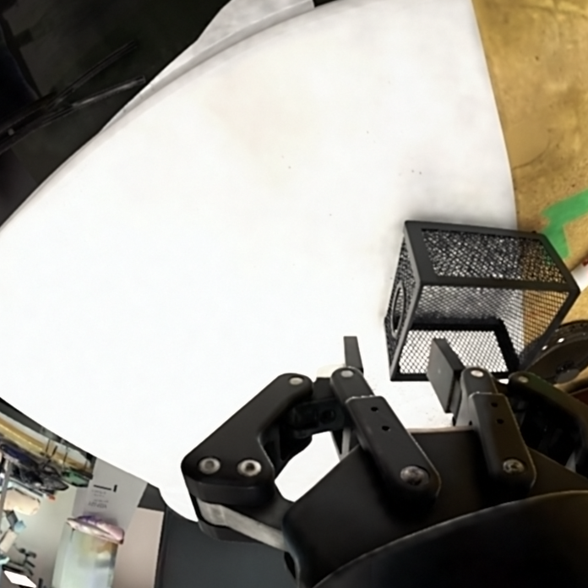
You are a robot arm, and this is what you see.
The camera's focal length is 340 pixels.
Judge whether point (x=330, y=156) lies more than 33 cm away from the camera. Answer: nope
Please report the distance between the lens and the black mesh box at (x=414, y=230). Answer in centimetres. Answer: Measured from the camera, the black mesh box at (x=414, y=230) is 20 cm away.
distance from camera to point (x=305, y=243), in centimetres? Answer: Point (x=305, y=243) has a depth from the camera of 23 cm.
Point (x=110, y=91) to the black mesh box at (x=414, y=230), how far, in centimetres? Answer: The distance of point (x=110, y=91) from the black mesh box at (x=414, y=230) is about 94 cm.
